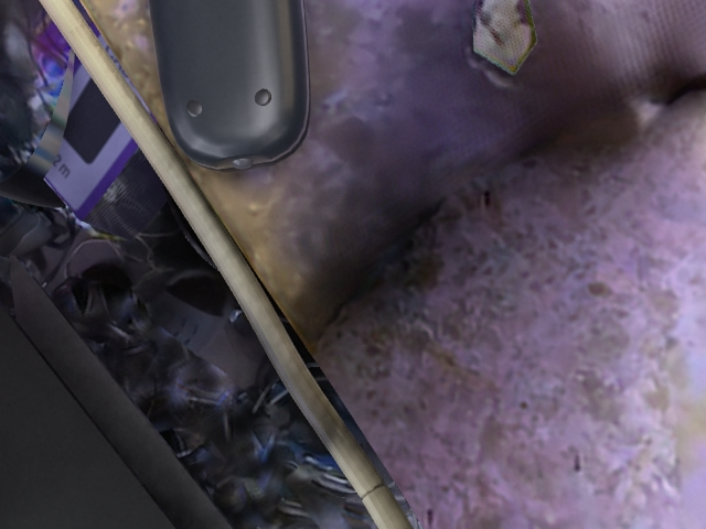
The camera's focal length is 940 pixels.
> How far off is the pale pointed scrap at column 495, row 19 from whoever took this picture (inches)? Format: JSON
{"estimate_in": 8.8}
> In terms of depth, which comes first from the camera: the spot at pixel column 365, row 407 or the spot at pixel column 114, row 425? Format: JSON
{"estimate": "spot at pixel column 365, row 407"}
> How far is the spot at pixel column 398, row 66 to the pale pointed scrap at column 495, row 19 (inches)? Format: JSON
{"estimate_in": 1.0}
> nearer the camera? the spot at pixel column 71, row 61 or the spot at pixel column 320, row 208
Format: JSON
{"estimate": "spot at pixel column 320, row 208"}
> Give me the range from the camera to the spot at pixel column 420, row 235. Report lengths in inches. Format: JSON
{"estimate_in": 8.6}
